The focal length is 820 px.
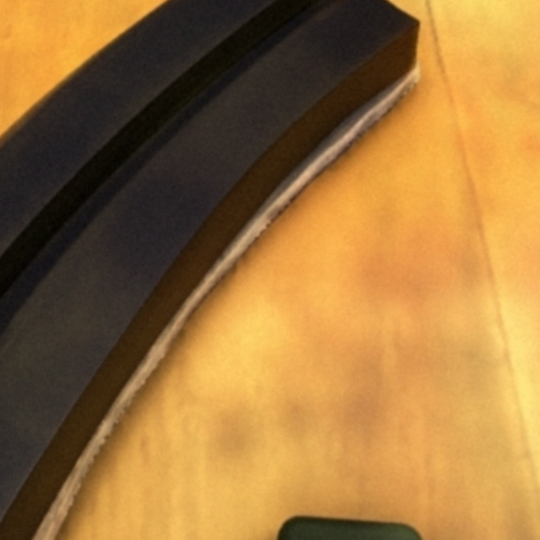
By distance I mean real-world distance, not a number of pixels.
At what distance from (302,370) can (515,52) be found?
0.139 metres

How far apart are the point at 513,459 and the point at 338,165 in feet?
0.338

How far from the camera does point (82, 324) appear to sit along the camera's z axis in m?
0.197

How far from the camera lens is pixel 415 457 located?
208mm

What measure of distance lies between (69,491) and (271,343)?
0.063 meters

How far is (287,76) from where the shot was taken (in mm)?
234

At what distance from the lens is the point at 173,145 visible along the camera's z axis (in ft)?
0.733

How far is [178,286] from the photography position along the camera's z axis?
0.701 ft

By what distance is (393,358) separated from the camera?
0.222 metres

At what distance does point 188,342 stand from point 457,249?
8.2 centimetres

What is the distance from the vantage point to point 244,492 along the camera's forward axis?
206 millimetres

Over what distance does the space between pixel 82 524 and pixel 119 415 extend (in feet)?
0.088

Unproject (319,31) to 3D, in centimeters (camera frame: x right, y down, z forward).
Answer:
(1.5, -7.1, 24.3)

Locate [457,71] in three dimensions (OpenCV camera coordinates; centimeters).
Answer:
(6.4, -6.8, 27.3)

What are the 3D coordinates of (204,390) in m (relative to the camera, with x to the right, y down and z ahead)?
(-0.017, 0.032, 0.221)

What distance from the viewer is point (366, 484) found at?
20.5 centimetres

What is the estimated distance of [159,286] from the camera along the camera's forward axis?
20.2 centimetres

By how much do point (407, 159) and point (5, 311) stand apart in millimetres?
125
